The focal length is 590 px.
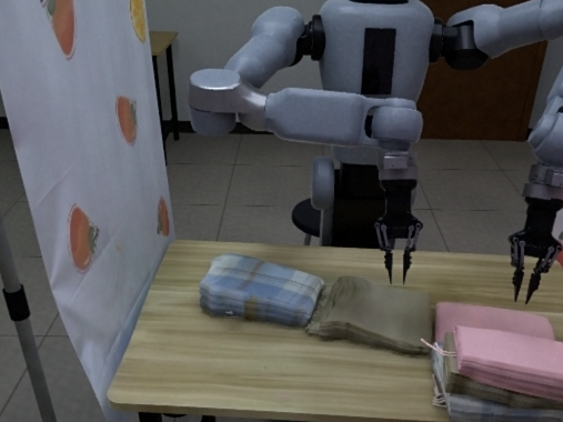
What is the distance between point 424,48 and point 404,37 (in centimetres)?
5.9

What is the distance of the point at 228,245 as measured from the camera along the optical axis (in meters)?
1.58

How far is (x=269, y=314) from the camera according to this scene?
1271mm

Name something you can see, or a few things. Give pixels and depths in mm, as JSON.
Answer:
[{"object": "olive green scarf", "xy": [368, 302], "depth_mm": 1292}, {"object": "blue plaid scarf", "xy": [232, 288], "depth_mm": 1290}, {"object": "pink scarf", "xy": [529, 358], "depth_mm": 993}]

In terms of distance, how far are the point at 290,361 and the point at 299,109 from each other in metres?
0.50

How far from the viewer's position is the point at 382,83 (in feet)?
4.47

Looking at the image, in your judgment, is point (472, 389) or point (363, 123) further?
point (363, 123)

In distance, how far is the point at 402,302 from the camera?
130.7 cm

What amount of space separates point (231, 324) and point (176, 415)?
889 millimetres

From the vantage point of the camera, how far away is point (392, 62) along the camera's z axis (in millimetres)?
1348

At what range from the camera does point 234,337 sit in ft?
4.08

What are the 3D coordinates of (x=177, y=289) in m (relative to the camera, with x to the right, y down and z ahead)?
(-0.248, 0.187, 1.400)

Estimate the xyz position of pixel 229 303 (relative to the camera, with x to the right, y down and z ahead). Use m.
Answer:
(-0.114, 0.204, 1.286)

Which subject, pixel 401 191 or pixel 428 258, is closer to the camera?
pixel 401 191

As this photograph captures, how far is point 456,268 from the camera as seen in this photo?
4.891ft

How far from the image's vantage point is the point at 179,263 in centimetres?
150.1

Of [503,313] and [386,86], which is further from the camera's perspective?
[386,86]

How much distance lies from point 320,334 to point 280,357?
100 mm
